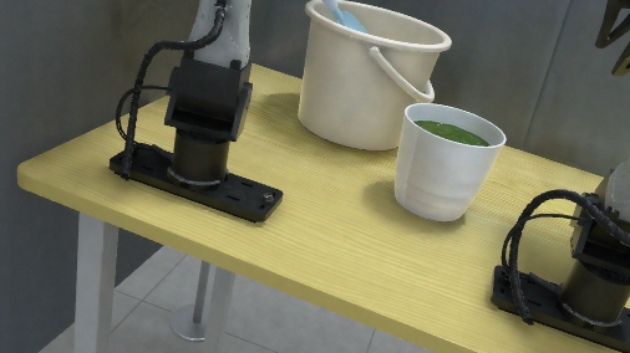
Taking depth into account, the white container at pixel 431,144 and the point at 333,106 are 22.2 centimeters apart.
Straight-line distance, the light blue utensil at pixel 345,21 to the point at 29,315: 63.1 centimeters.
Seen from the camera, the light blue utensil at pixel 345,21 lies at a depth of 99.1 centimeters.
